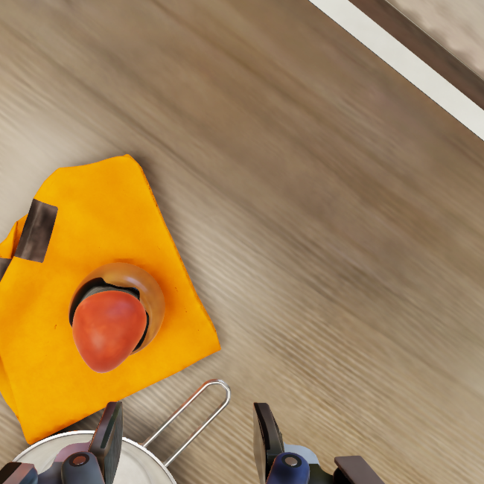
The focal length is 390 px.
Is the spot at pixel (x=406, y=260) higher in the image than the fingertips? Yes
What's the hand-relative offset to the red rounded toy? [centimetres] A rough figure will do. 5 cm to the left; 3 cm up; 3 cm forward
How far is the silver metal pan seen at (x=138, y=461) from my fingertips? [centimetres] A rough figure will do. ~14 cm
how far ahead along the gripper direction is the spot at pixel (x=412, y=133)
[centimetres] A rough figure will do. ~10 cm
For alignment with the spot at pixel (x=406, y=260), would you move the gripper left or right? Right
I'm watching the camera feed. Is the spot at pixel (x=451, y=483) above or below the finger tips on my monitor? Below
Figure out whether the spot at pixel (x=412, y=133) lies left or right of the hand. Right
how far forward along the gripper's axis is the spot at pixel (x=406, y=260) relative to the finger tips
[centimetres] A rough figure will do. ~11 cm
